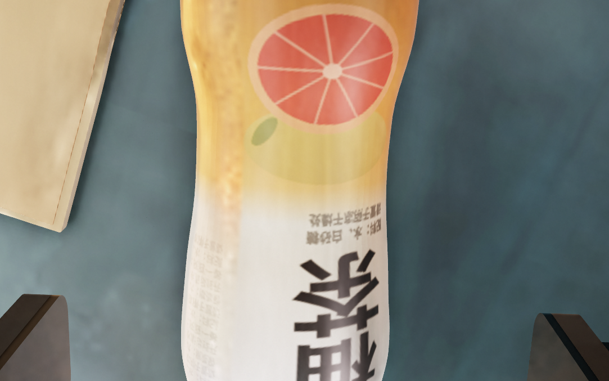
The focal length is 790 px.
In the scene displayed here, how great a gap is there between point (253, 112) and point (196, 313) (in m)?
0.064

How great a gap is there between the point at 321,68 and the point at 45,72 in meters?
0.104

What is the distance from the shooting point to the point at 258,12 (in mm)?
199

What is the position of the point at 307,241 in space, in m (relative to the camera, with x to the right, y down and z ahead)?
(0.001, 0.014, 0.218)

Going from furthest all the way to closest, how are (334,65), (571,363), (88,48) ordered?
(88,48) > (334,65) > (571,363)

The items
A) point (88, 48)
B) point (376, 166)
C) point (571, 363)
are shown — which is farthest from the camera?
point (88, 48)

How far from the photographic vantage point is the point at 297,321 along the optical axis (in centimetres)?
22.1

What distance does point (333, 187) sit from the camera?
0.216m

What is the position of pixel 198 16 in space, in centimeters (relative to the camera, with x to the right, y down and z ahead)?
(-2.8, -4.6, 20.9)

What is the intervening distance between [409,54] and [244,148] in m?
0.054

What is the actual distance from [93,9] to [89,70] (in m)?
0.020

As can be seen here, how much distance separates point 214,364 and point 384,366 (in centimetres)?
5.5

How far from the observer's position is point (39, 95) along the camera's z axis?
0.260 metres

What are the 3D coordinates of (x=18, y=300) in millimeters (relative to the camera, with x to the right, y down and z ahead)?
(-49, 19, 137)

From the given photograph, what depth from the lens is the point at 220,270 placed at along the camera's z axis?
0.225 metres

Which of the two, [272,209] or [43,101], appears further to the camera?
[43,101]

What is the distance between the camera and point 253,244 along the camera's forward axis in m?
0.219

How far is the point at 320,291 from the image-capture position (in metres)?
0.221

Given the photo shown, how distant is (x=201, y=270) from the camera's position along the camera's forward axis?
23.0 centimetres

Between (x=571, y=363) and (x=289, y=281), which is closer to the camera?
(x=571, y=363)

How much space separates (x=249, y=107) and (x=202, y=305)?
61 millimetres

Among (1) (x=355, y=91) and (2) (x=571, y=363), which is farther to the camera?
(1) (x=355, y=91)

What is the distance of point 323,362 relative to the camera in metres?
0.225
